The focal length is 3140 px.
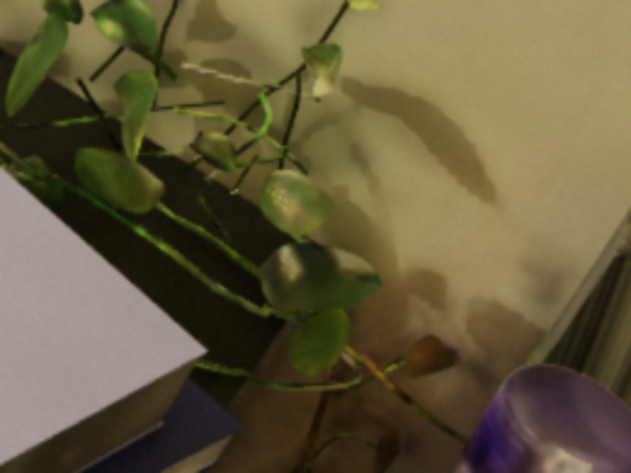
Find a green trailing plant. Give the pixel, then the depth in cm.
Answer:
(297, 272), 171.6 cm

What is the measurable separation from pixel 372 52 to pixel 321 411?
212 mm

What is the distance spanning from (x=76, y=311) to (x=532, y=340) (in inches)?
15.78

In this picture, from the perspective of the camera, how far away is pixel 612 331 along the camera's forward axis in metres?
1.717

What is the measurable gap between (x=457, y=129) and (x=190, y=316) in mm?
200

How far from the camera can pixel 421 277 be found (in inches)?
71.80

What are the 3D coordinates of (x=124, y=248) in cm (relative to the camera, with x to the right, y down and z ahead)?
(-10.4, 0.7, 171.2)

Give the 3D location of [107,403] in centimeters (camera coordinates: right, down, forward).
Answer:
(-9.6, 7.7, 145.3)

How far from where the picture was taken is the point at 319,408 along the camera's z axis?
181.8 cm

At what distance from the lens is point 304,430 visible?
1.889 metres

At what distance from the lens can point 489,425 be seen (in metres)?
1.614

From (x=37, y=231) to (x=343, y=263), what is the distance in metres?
0.234

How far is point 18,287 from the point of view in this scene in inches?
58.76

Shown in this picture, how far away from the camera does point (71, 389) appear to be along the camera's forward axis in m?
1.449

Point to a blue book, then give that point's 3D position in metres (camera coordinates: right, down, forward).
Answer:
[205, 432], at (-0.055, 0.098, 1.561)

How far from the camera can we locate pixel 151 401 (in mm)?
1510
